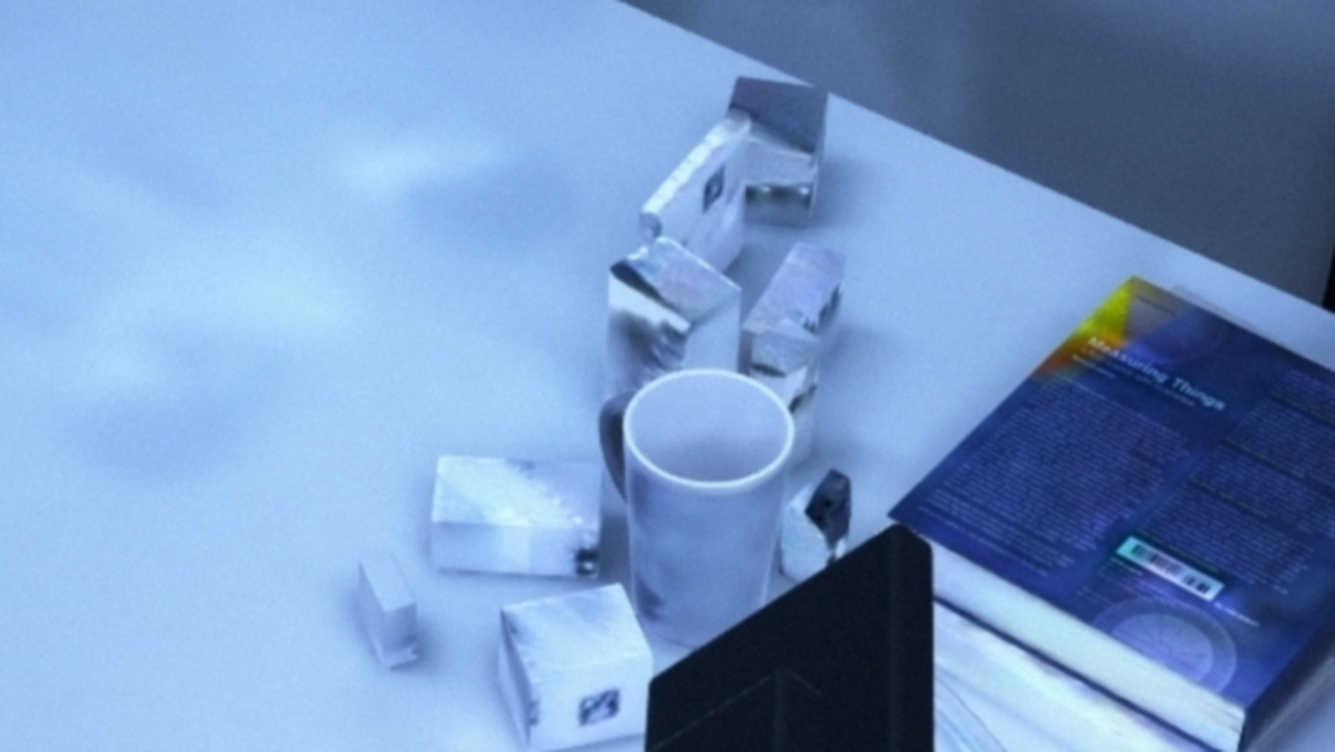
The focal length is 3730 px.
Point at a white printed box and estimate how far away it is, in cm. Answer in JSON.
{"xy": [567, 685], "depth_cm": 187.3}
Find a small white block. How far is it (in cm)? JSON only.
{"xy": [385, 598], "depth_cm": 192.4}
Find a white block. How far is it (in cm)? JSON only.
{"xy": [510, 512], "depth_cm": 197.7}
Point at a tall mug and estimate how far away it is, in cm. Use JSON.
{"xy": [700, 491], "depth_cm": 186.0}
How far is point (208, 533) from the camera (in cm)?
202.6
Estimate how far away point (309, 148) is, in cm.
225.9
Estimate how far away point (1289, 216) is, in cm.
261.9
